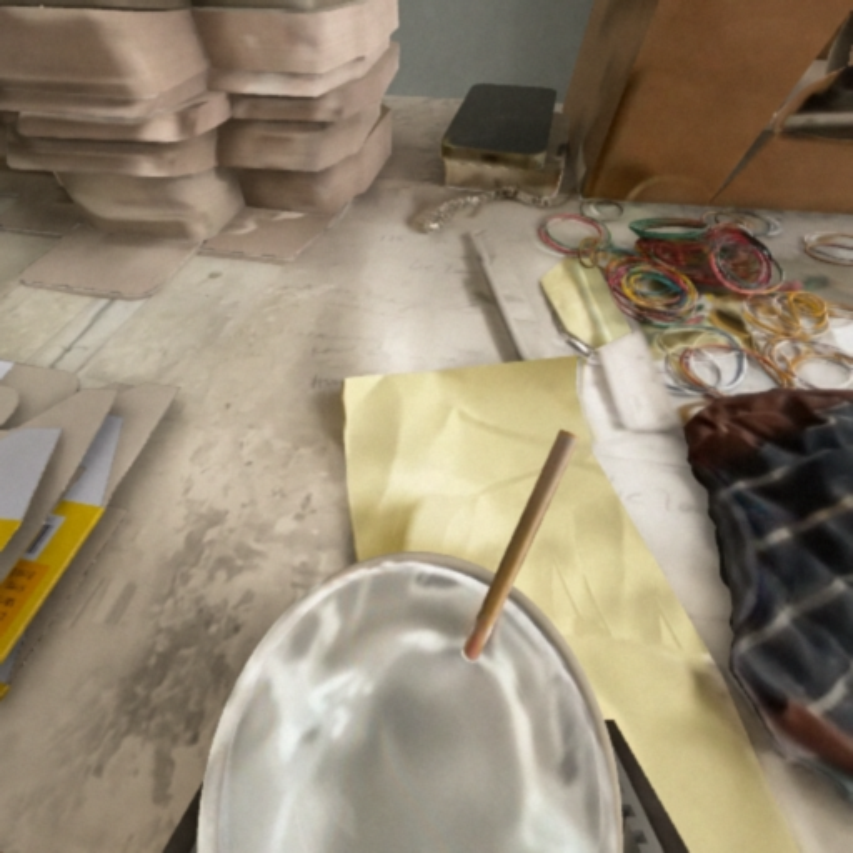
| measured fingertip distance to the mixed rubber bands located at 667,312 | 22.5 centimetres |
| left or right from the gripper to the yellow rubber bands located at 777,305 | Right |
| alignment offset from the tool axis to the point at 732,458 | 12.7 centimetres right, 5.1 centimetres up |
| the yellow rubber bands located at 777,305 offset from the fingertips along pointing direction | 15.3 centimetres |
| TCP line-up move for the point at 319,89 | 6.2 centimetres left, 24.4 centimetres up |
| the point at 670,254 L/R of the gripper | Right |
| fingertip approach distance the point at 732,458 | 7.6 centimetres |
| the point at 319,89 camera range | 21.8 centimetres |
